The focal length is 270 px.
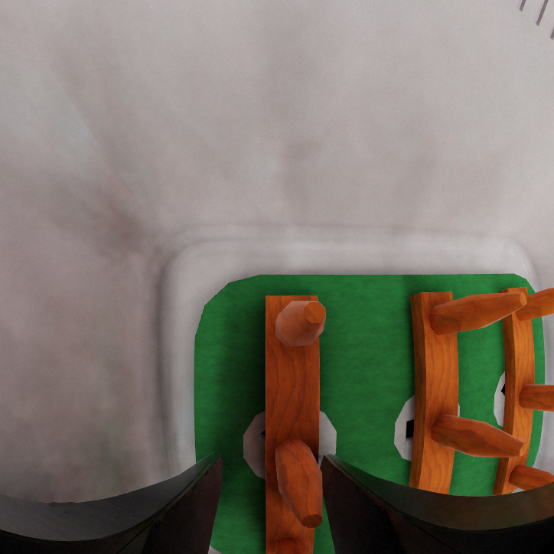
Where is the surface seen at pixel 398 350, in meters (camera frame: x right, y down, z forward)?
(0.059, 0.036, 0.120)

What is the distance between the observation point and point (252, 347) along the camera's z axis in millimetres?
117

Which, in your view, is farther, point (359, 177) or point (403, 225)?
point (403, 225)

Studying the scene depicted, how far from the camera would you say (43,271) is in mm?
62

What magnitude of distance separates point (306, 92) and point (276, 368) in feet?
0.332

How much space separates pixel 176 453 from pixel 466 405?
6.14 inches

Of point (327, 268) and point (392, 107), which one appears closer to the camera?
point (392, 107)

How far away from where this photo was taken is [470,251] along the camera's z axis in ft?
0.498

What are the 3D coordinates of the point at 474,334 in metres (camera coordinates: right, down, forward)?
(0.112, 0.033, 0.124)

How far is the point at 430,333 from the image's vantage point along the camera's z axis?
0.112m

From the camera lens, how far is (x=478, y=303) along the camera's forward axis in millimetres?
83

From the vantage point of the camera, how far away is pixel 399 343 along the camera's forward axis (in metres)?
0.121

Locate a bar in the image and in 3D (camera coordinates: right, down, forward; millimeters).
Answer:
(293, 337), at (5, 18, 77)

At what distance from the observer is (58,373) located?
0.063 m

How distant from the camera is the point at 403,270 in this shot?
0.146 m

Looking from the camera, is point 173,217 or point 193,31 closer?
point 193,31

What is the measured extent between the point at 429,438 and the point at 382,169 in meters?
0.125
